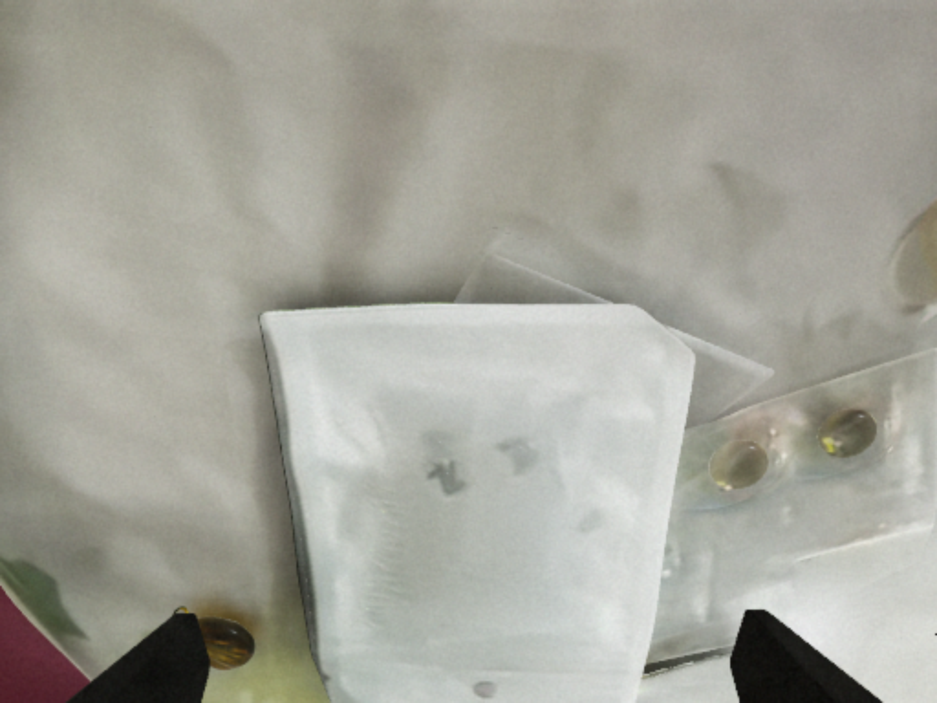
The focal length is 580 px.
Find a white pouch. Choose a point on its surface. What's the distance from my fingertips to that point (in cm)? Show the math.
Where the fingertips would meet: at (466, 637), depth: about 9.6 cm
White pouch: at (507, 476), depth: about 11.1 cm
Ahead = object depth - fingertip depth = 11.1 - 9.6 = 1.5 cm
Right of the fingertips: about 0.8 cm
Down from the fingertips: about -2.3 cm
Total distance = sqrt(ahead^2 + right^2 + down^2) = sqrt(1.5^2 + 0.8^2 + (-2.3)^2) = 2.9 cm
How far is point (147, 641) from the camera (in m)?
0.086
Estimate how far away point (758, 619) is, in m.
0.088
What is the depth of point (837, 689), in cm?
7.2
